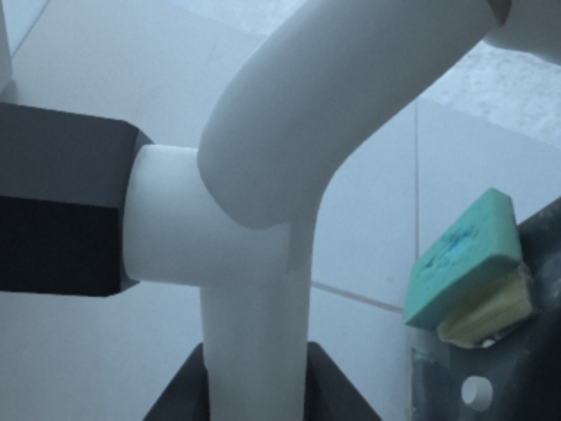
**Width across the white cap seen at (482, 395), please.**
About 0.9 inches

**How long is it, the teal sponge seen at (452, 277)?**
About 4.8 inches

